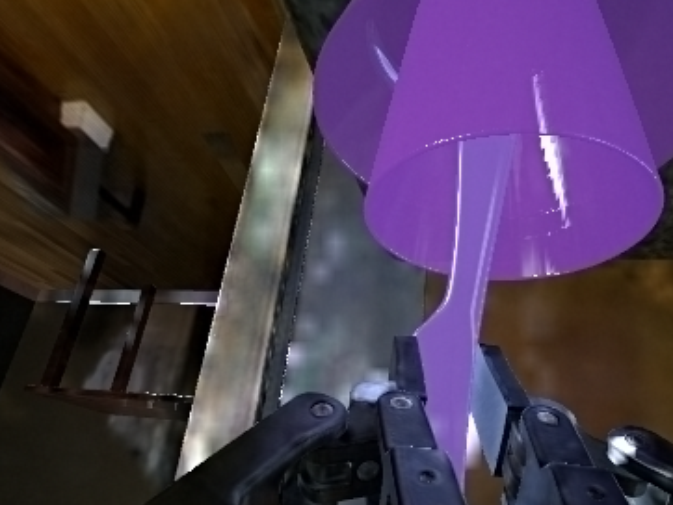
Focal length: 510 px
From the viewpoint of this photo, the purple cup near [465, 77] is 12.1 centimetres away.
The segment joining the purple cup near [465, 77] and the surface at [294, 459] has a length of 9.3 centimetres.
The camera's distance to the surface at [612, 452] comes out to 11.1 centimetres.
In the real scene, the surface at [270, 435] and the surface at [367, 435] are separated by 2.4 centimetres, point to point.
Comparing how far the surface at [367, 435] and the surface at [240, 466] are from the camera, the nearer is the surface at [240, 466].
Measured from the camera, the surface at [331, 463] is 11.2 centimetres away.
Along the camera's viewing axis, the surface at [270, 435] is 10.3 centimetres out.
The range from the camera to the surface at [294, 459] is 10.2 centimetres.
